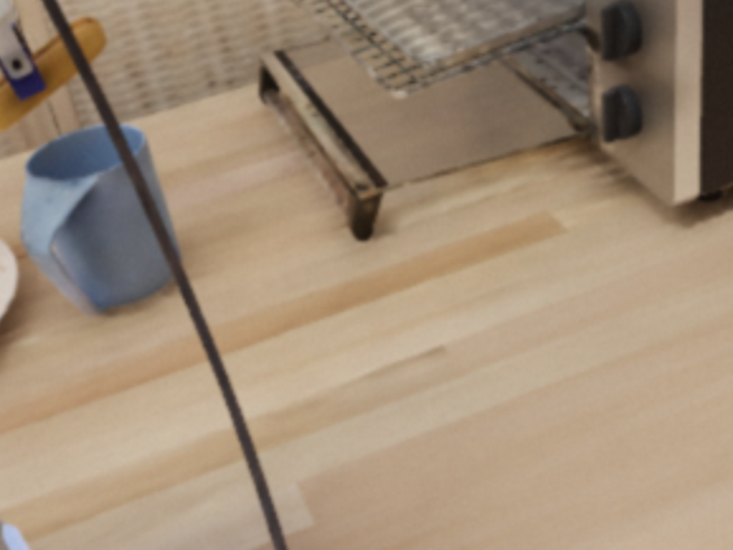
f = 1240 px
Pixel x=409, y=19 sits 91 centimetres from the camera.
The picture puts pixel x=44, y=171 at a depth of 84 centimetres.
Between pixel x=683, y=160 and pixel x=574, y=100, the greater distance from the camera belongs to pixel x=574, y=100.
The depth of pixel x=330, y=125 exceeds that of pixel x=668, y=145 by 16 centimetres.
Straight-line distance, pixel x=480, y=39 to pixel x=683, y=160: 16 centimetres.
